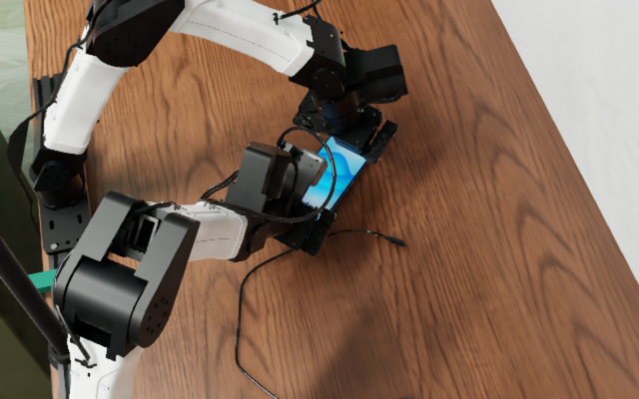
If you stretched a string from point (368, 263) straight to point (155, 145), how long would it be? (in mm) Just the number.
400
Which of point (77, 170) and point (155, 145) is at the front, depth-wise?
point (77, 170)
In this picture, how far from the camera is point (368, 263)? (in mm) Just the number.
1198
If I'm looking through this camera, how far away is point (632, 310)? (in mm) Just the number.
1153
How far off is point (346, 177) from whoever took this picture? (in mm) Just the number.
1272
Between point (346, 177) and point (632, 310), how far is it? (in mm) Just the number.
455
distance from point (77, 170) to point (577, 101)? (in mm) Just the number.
740
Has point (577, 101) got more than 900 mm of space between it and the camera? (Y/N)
Y.
